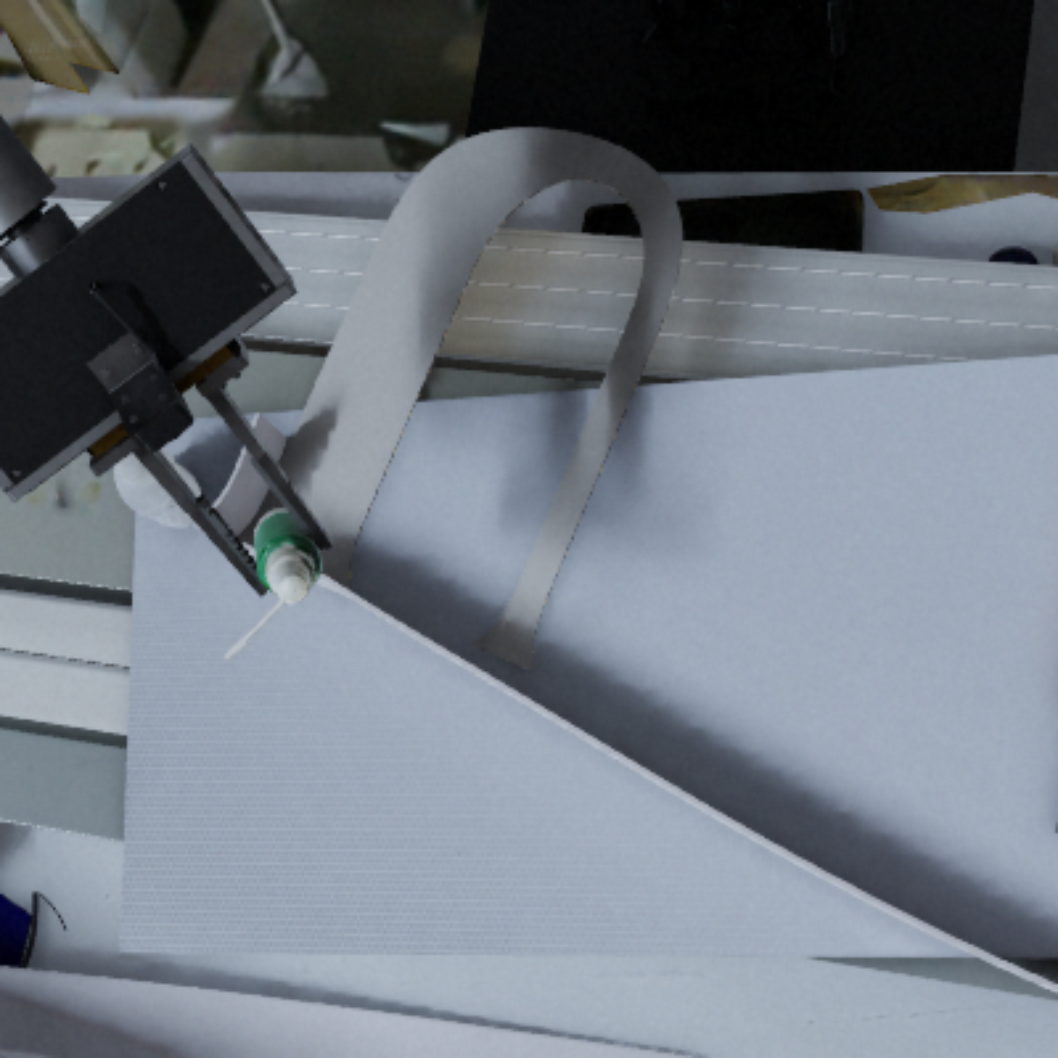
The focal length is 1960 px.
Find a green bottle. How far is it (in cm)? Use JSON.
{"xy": [279, 554], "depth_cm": 90.0}
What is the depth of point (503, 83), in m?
1.872
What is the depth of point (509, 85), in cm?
187.0
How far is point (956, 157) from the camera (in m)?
1.738
